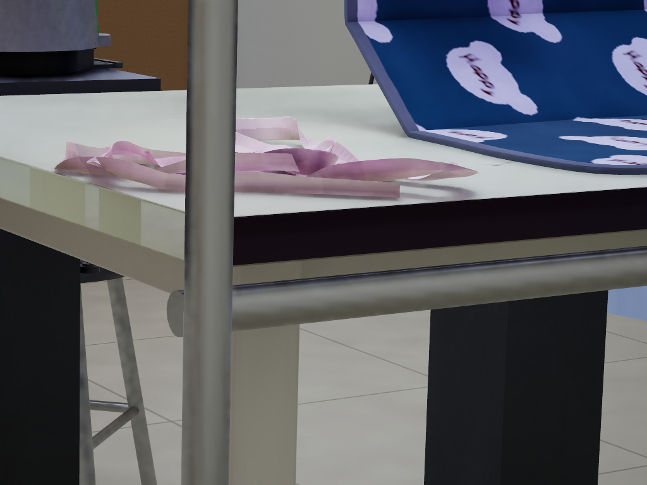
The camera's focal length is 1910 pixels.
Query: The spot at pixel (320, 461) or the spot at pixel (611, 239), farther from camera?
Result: spot at pixel (320, 461)
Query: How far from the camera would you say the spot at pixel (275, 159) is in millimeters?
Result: 1010
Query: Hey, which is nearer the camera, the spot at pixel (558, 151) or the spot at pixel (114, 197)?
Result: spot at pixel (114, 197)
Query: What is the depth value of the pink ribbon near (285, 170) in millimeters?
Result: 1018
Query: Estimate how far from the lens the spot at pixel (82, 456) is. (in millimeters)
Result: 2463
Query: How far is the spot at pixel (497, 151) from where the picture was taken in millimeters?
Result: 1166
